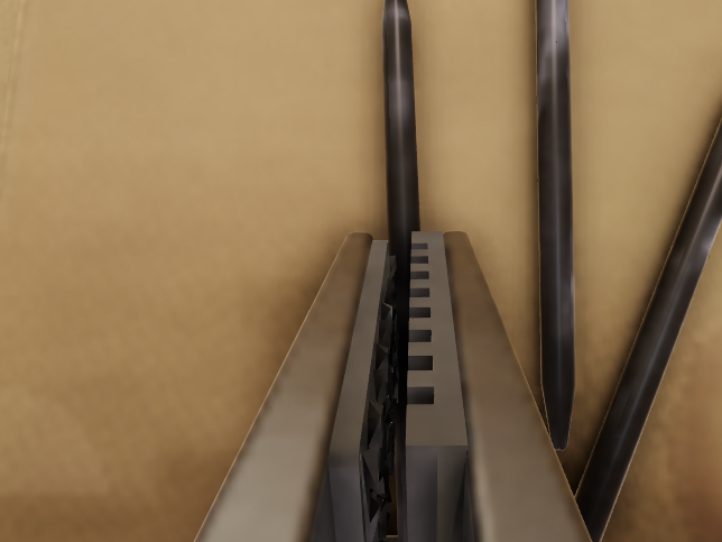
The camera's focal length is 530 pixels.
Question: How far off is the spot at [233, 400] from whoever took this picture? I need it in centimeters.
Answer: It's about 8.2 cm away.

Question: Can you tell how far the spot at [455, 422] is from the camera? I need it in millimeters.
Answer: About 35 mm from the camera.

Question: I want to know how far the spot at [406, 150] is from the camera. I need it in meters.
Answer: The spot at [406, 150] sits about 0.077 m away.

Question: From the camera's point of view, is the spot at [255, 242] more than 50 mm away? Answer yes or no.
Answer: yes

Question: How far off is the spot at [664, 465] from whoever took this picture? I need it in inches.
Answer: Roughly 2.8 in.

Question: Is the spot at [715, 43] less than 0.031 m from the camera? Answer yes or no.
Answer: no

